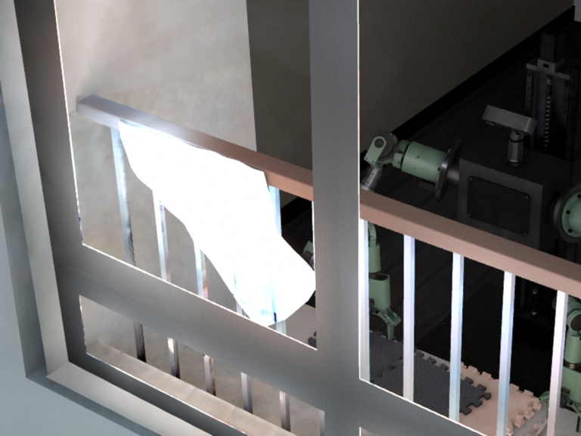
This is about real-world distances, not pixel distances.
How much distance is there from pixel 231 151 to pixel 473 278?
7.733 ft

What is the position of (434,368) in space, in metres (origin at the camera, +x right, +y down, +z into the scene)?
(0.413, 0.430, 4.377)

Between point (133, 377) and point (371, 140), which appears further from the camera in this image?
point (371, 140)

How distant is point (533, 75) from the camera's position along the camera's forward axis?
4.407 m

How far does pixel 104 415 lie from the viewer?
3963 mm

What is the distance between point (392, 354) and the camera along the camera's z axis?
14.648 feet

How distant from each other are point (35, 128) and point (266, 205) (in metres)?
0.632

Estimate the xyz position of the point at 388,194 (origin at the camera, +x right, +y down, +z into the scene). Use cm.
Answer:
(40.4, -9.5, 630.5)

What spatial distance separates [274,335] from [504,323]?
0.538 meters

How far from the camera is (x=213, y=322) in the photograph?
3.624m

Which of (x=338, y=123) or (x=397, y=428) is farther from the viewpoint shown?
(x=397, y=428)

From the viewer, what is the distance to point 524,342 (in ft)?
15.706

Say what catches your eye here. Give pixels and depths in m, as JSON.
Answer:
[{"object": "white hanging cloth", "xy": [216, 225], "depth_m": 3.710}, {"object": "metal railing", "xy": [436, 232], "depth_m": 3.271}]

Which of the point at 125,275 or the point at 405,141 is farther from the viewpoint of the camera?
the point at 405,141

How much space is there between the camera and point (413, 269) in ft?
11.186

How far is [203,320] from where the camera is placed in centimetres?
364.8

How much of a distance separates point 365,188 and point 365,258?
112.1 cm

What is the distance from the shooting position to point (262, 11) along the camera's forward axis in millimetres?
5580
